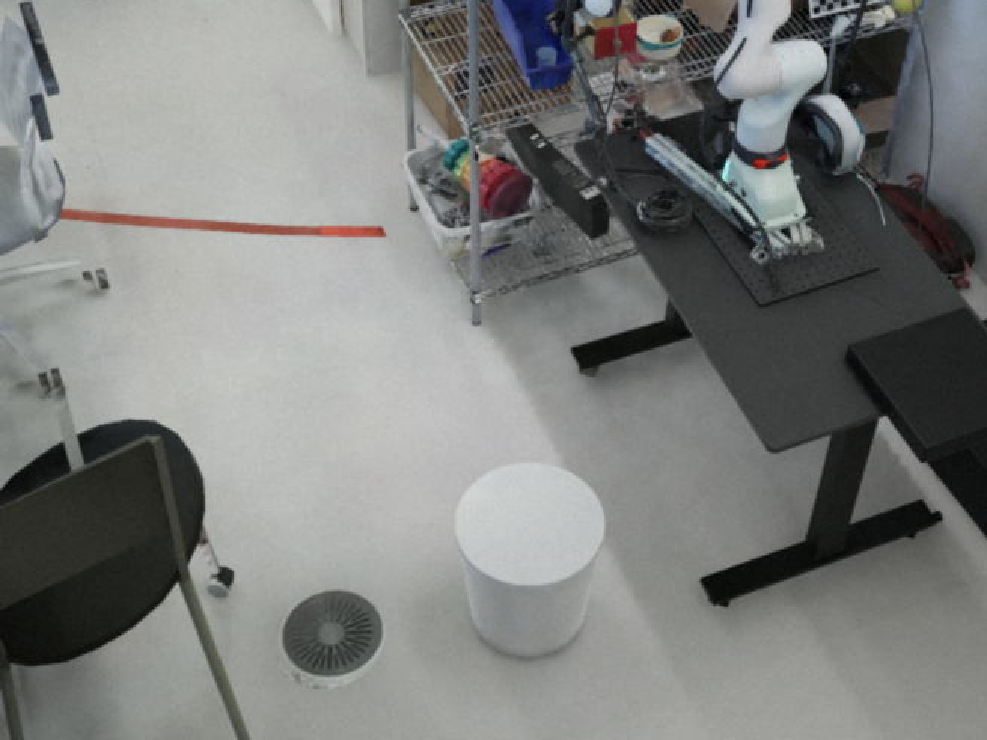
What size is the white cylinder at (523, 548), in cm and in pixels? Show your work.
Physical span ≈ 43.6 cm
Edge pixels: (498, 649), (545, 464)
Apparent span = sqrt((545 - 498)^2 + (649 - 464)^2) = 191 px
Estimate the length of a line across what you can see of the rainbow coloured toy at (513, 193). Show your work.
Physical span ≈ 15.1 cm
Edge pixels: (491, 217), (530, 177)
Apparent span = sqrt((530 - 491)^2 + (217 - 177)^2) = 56 px
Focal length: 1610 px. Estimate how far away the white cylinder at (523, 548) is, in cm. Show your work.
Depth = focal length * physical span / apparent span = 1610 * 43.6 / 191 = 367.5 cm
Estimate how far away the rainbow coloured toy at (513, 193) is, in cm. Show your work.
Depth = focal length * physical span / apparent span = 1610 * 15.1 / 56 = 434.1 cm
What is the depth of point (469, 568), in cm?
354.3
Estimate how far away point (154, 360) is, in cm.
432.5
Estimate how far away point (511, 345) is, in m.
4.412
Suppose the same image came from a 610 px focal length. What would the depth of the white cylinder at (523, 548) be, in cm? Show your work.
Depth = focal length * physical span / apparent span = 610 * 43.6 / 191 = 139.2 cm
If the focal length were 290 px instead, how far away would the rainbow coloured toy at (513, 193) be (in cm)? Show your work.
Depth = focal length * physical span / apparent span = 290 * 15.1 / 56 = 78.2 cm
